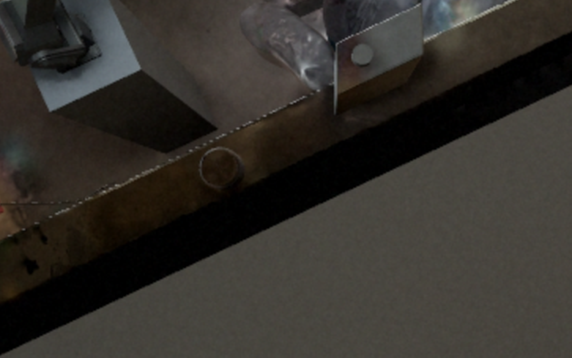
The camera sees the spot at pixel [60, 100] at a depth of one hundred seven centimetres.
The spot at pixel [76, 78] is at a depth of one hundred seven centimetres.
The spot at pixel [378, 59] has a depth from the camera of one hundred thirty-two centimetres.
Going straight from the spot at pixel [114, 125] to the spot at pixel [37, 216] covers sixty-four centimetres.
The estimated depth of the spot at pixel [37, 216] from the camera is one hundred eighty-four centimetres.
